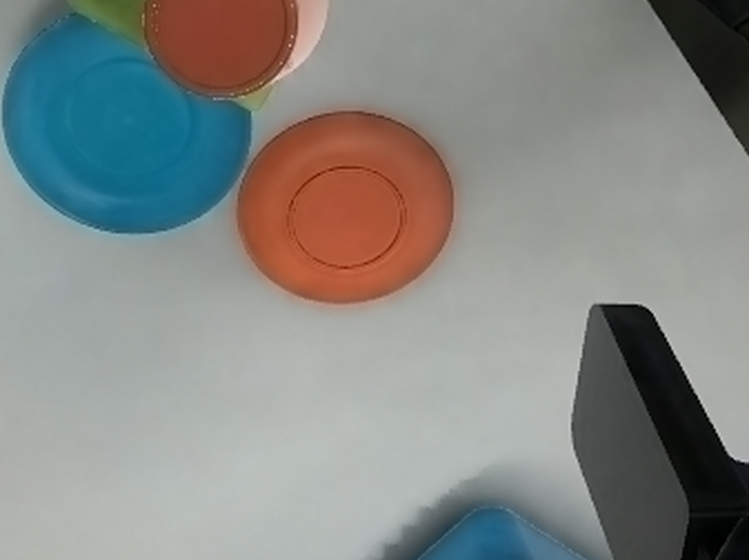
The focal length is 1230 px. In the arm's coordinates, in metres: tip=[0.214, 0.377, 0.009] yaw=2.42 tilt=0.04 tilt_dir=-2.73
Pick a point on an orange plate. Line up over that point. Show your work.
Orange plate: at (376, 236)
Where the gripper would land: (250, 64)
Gap right in the image ≈ 0.062 m
Gap up in the image ≈ -0.179 m
Image right, in the arm's axes = (cos(yaw), sin(yaw)) = (cos(2.42), sin(2.42)) = (-0.751, 0.661)
Image up, in the arm's axes = (-sin(yaw), cos(yaw)) = (-0.661, -0.751)
Move = gap right × image right + gap up × image up = 0.062 × (-0.751, 0.661) + (-0.179) × (-0.661, -0.751) = (0.072, 0.175) m
Goal = tip + move = (0.214, 0.377) + (0.072, 0.175) = (0.286, 0.552) m
Distance to move = √(0.072² + 0.175²) = 0.189 m
Lined up already (within 0.02 m)? 0.189 ≥ 0.02, so no
